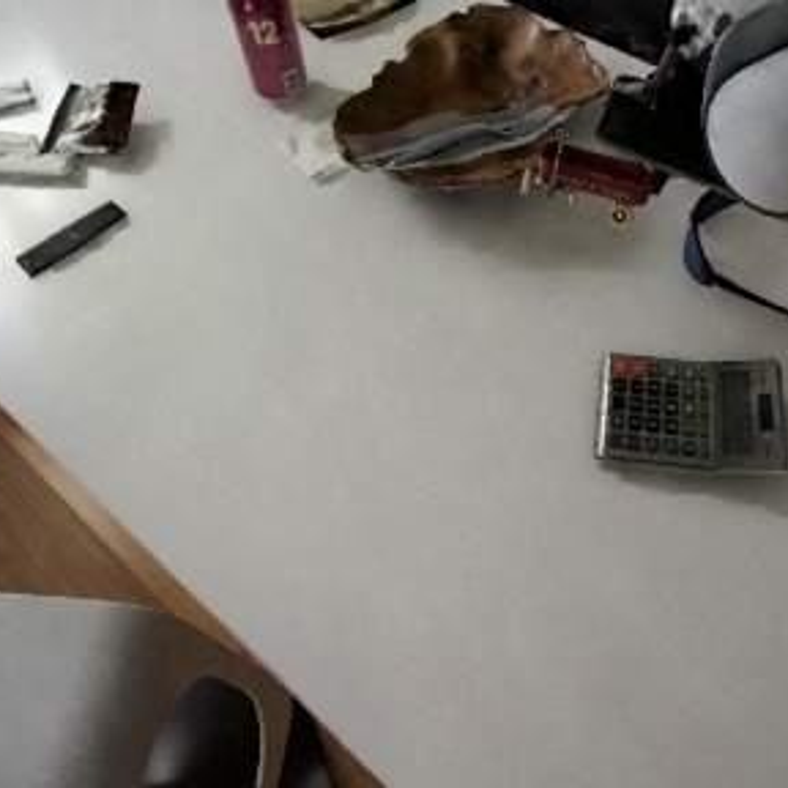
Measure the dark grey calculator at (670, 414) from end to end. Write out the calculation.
Actual size ≈ 14.5 cm
Opposite edges: (596, 412), (784, 419)
Size in pixels = sqrt((784 - 596)^2 + (419 - 412)^2) = 188 px
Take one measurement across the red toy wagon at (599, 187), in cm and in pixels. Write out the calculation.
Actual size ≈ 8.9 cm
Opposite edges: (539, 158), (636, 205)
Size in pixels = sqrt((636 - 539)^2 + (205 - 158)^2) = 108 px
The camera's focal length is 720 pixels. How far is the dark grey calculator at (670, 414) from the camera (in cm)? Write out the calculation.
Depth = focal length * actual size / size in pixels = 720 * 14.5 / 188 = 55.5 cm
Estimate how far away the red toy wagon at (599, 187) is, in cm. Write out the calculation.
Depth = focal length * actual size / size in pixels = 720 * 8.9 / 108 = 59.3 cm
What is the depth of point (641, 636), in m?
0.500
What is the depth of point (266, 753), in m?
0.958
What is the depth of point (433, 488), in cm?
56.2
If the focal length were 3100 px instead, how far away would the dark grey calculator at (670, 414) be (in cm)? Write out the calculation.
Depth = focal length * actual size / size in pixels = 3100 * 14.5 / 188 = 239.1 cm
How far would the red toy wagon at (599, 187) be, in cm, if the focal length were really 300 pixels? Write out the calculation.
Depth = focal length * actual size / size in pixels = 300 * 8.9 / 108 = 24.7 cm
